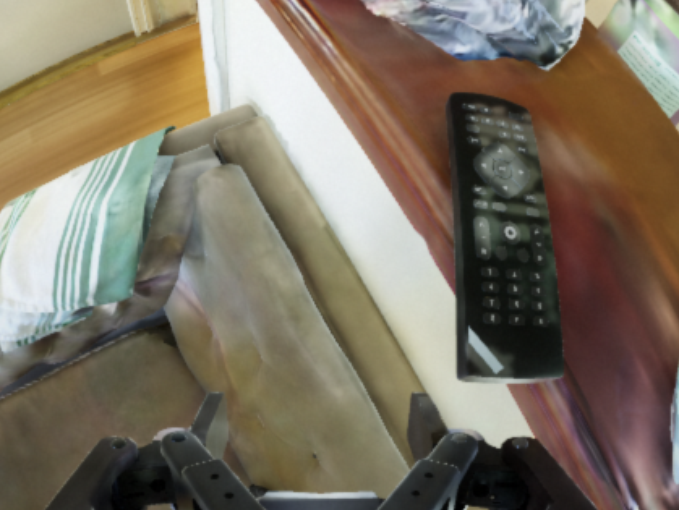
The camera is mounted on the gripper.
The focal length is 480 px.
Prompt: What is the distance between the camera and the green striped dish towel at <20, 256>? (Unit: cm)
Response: 53.4 centimeters.

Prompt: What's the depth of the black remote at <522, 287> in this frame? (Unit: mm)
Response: 223 millimeters.

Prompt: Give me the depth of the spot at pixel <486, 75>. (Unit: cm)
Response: 30.2 centimeters.

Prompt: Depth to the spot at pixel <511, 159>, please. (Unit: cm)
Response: 25.3 centimeters.

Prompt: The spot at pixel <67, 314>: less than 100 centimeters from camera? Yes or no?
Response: Yes.

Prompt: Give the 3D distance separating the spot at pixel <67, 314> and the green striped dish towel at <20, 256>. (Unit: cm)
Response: 11.5 centimeters.

